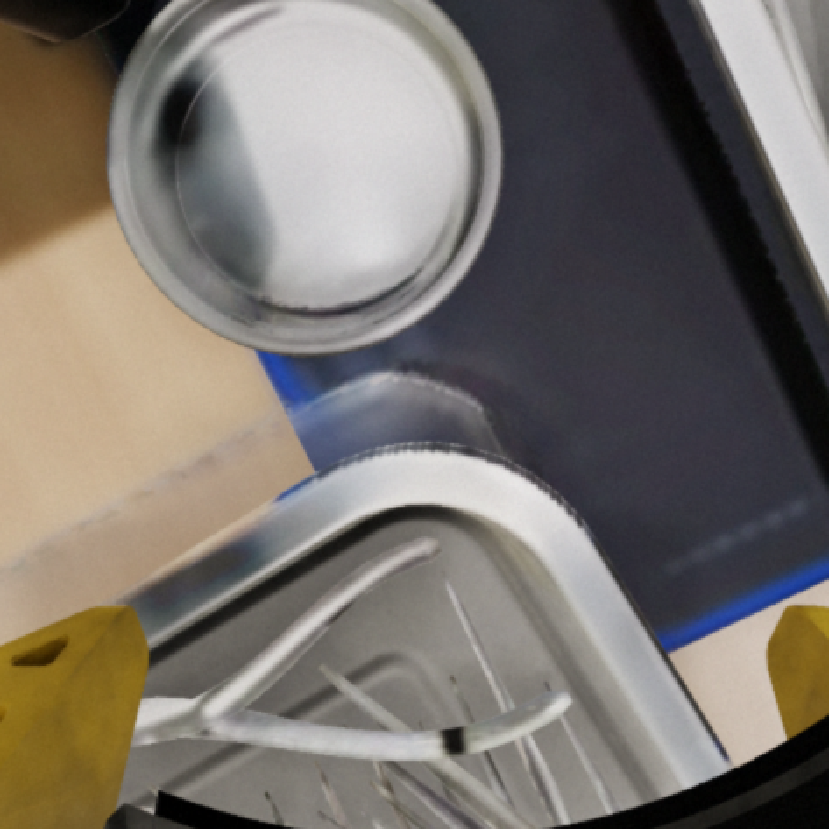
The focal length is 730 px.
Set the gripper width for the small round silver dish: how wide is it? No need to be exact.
~8 centimetres
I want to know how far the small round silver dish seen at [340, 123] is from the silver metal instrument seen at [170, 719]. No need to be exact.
~14 centimetres
